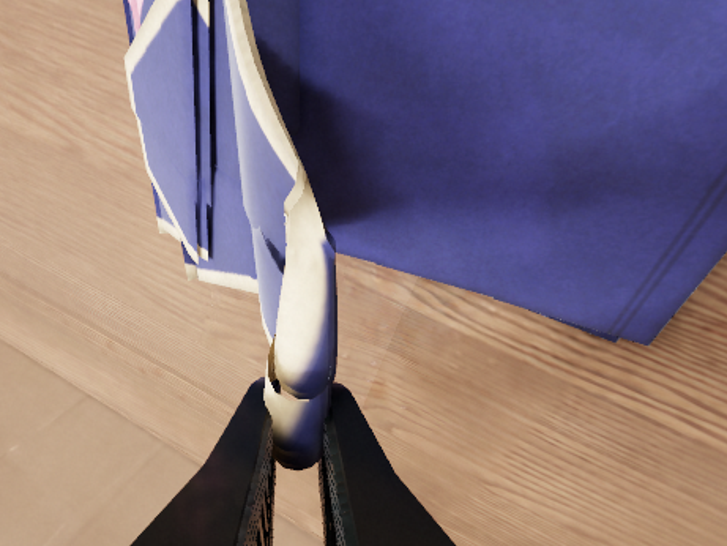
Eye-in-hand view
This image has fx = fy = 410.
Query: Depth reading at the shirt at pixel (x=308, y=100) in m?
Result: roughly 0.230 m
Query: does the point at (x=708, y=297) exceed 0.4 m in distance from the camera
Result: nope
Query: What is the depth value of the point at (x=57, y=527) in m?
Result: roughly 0.371 m
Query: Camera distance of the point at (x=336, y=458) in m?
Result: roughly 0.059 m
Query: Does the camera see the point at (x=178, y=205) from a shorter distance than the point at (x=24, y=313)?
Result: yep
